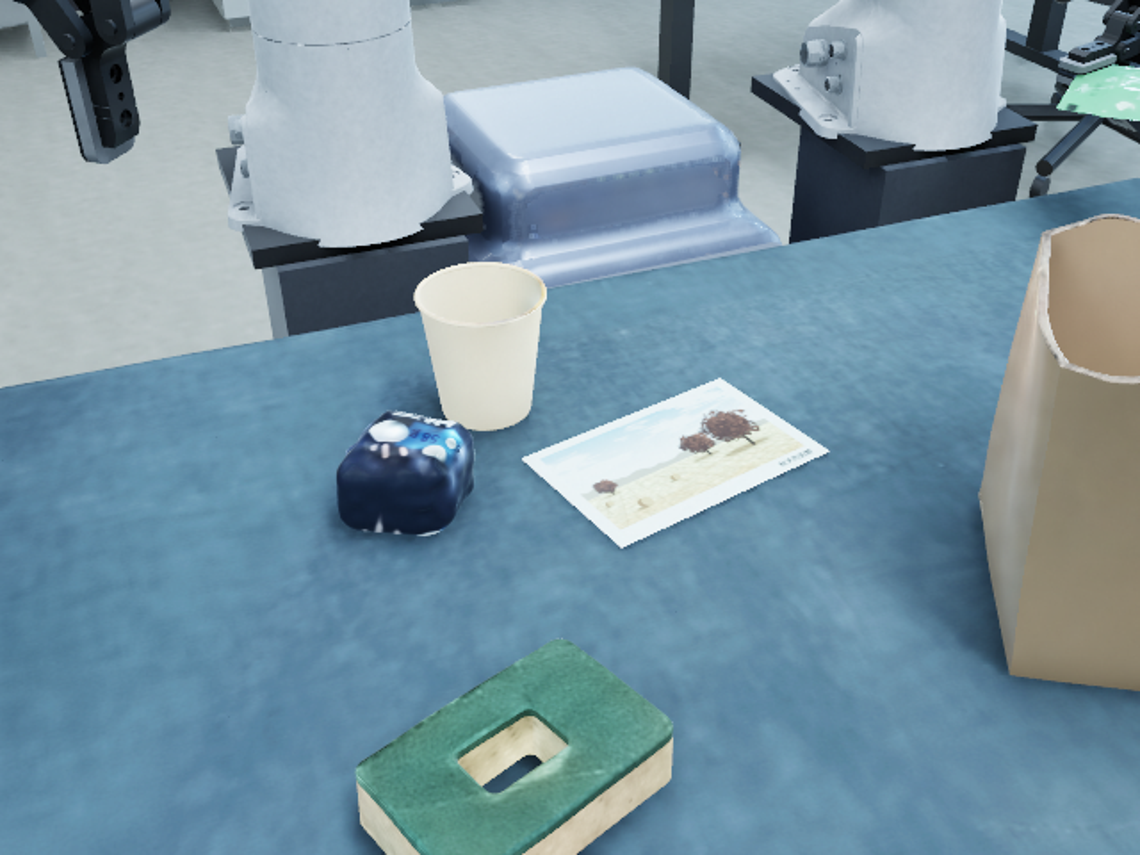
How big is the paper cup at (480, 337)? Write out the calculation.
True span ~ 9.8 cm
Endpoints: (480, 262), (480, 430)
Span in the image = 430 - 262 = 168 px
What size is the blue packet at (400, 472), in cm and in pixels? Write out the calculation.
True span ~ 7.1 cm
Endpoints: (338, 467), (473, 479)
Span in the image = sqrt((473 - 338)**2 + (479 - 467)**2) = 136 px
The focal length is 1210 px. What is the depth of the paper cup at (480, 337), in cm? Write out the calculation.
Depth = focal length * true span / span in the image = 1210 * 9.8 / 168 = 70.6 cm
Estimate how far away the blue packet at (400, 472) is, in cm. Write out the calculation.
Depth = focal length * true span / span in the image = 1210 * 7.1 / 136 = 63.2 cm
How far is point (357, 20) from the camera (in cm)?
80.2
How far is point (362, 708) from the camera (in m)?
0.522
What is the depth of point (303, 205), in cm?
86.5
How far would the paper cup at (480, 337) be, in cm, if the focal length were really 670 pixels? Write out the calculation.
Depth = focal length * true span / span in the image = 670 * 9.8 / 168 = 39.1 cm
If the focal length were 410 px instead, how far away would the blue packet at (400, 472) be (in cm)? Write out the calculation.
Depth = focal length * true span / span in the image = 410 * 7.1 / 136 = 21.4 cm
